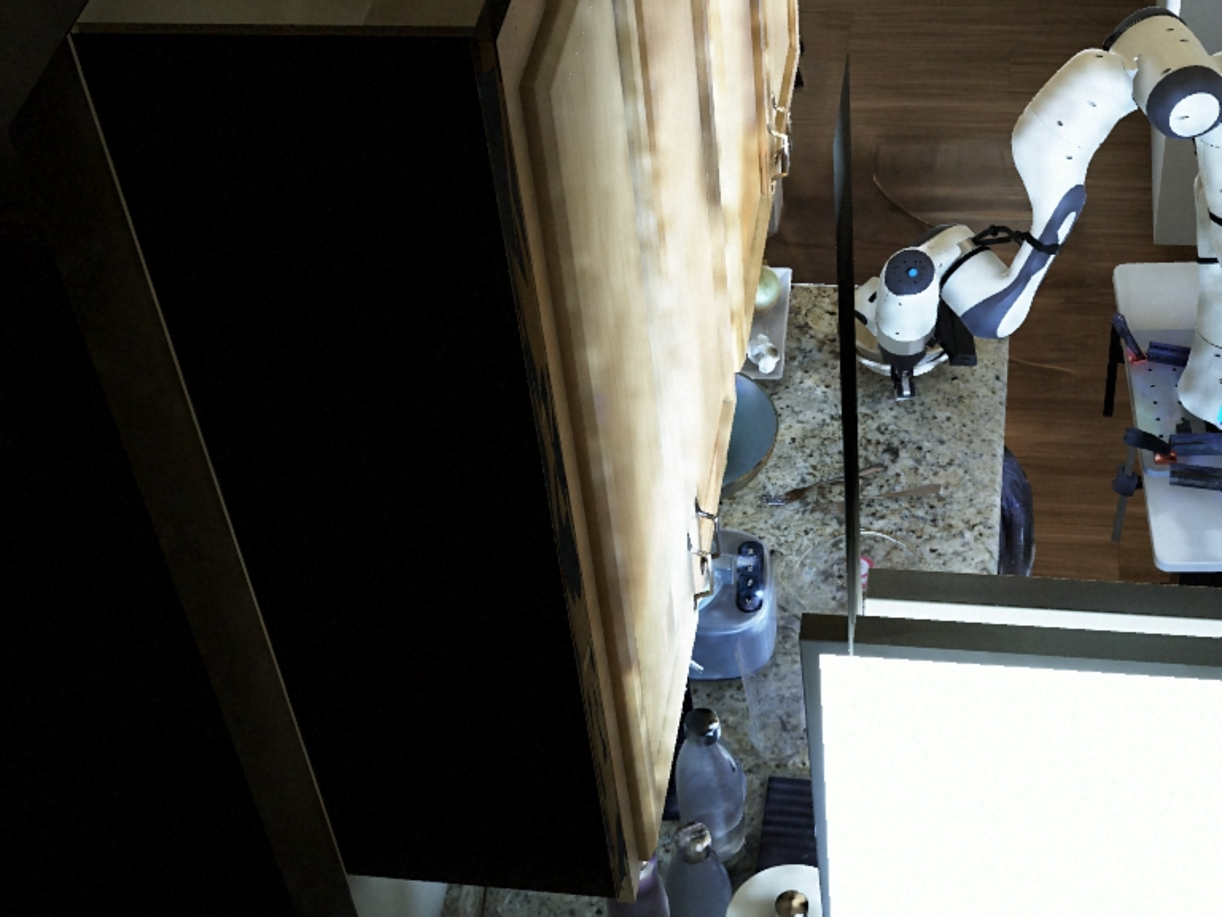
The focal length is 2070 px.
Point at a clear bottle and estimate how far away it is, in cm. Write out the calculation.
Location: (713, 776)
Endpoints: (676, 793), (741, 787)
Size in pixels = √((741 - 676)² + (793 - 787)²) = 65 px
Physical size ≈ 8.2 cm
Depth = focal length · physical size / size in pixels = 2070 · 8.2 / 65 = 261.1 cm
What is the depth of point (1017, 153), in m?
2.82
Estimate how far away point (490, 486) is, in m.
1.73
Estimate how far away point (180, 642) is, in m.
4.32
